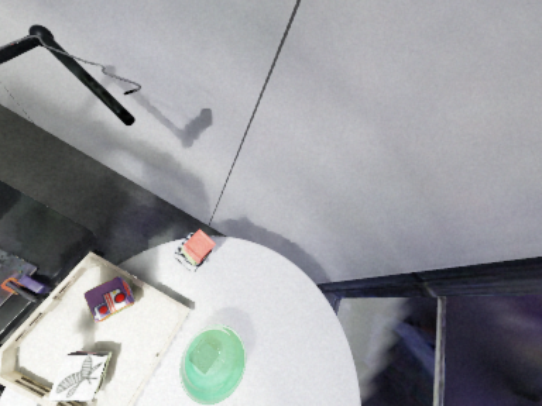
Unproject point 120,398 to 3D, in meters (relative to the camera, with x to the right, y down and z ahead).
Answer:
(-0.360, 0.467, 0.524)

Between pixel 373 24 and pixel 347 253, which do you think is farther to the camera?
pixel 347 253

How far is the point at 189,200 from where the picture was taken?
5.151 feet

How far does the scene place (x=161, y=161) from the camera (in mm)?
1273

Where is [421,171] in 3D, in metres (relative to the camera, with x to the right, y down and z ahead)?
(0.423, -0.089, 0.668)

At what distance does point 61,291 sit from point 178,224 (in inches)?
48.41

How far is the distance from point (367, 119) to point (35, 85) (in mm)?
1681

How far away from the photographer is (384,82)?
0.526m

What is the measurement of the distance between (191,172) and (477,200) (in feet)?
3.876

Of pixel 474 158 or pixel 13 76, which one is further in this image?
pixel 13 76

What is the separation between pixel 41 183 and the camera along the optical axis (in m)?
1.516

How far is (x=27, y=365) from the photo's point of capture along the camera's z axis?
19.20 inches

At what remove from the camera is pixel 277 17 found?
50.5cm

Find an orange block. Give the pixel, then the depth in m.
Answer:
(195, 241), 0.545 m

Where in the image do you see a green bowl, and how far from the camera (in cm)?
(215,377), 55.5 cm

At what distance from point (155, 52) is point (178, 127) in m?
0.300

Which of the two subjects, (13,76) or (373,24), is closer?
(373,24)

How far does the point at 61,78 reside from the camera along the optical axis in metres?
1.024

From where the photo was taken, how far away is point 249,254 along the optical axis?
77.3cm
